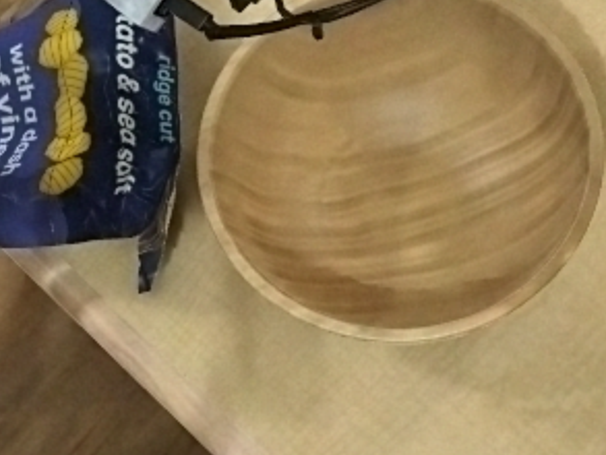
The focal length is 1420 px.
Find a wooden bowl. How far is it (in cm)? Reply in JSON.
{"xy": [362, 201], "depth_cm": 108.1}
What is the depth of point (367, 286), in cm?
103.5
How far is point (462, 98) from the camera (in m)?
1.077
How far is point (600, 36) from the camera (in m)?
1.111
